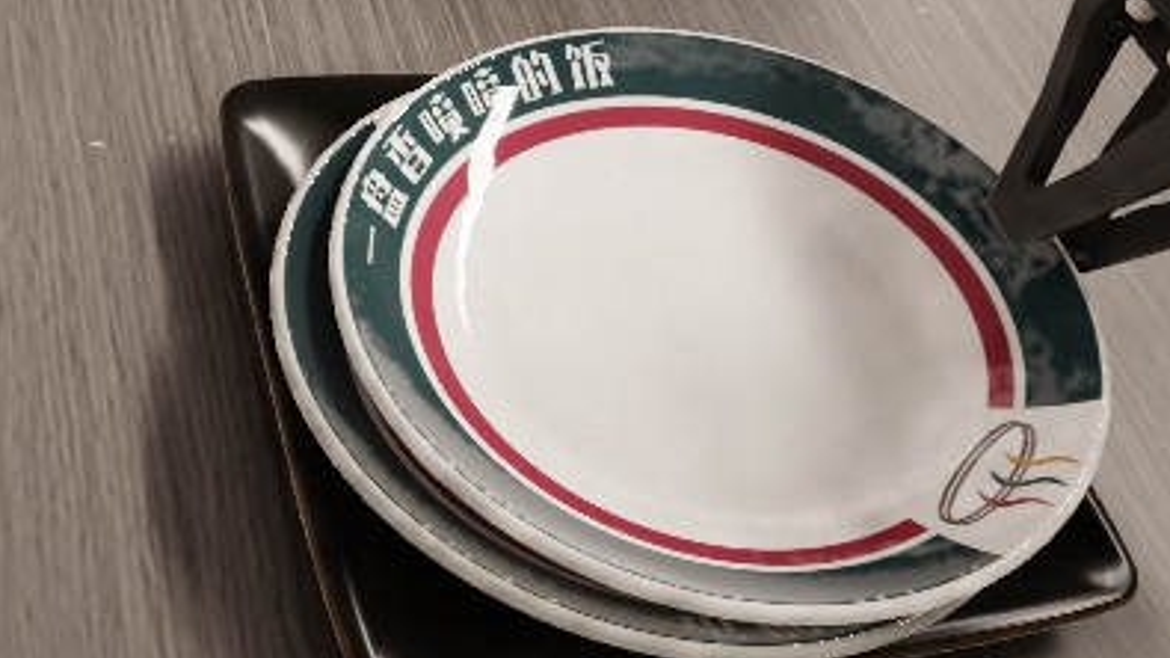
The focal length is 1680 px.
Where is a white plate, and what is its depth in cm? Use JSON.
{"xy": [676, 235], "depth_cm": 46.8}
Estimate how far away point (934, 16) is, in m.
0.618
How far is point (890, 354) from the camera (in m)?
0.446
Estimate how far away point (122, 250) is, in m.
0.457
